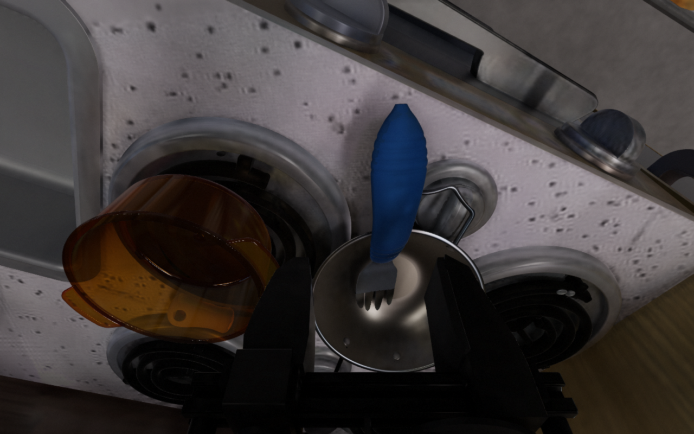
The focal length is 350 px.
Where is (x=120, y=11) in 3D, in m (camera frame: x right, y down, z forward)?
(-0.090, -0.082, 0.140)

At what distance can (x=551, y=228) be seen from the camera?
0.20 metres

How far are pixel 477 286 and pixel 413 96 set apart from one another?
0.09 meters

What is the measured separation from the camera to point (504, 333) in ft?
0.31

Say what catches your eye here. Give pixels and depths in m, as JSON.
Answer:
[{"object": "fork", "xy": [406, 152], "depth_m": 0.138}, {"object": "amber transparent pot", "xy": [186, 260], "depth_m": 0.197}, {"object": "panel knob", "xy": [599, 139], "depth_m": 0.233}]

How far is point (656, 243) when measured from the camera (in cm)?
21.0

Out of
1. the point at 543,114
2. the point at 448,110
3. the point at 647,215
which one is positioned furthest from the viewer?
the point at 543,114

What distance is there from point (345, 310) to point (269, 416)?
143mm

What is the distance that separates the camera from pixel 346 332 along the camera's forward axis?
21.9 centimetres

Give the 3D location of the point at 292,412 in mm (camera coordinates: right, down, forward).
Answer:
(-14, 49, 87)

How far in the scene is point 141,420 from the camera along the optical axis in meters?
0.34

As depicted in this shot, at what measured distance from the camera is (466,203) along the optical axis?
168 mm

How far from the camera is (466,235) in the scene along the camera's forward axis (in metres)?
0.20

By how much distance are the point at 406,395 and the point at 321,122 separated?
12.2 cm

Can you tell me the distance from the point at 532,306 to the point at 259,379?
0.20m

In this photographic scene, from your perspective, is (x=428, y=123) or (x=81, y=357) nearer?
(x=428, y=123)

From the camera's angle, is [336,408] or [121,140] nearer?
[336,408]

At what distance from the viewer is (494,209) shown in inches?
7.55
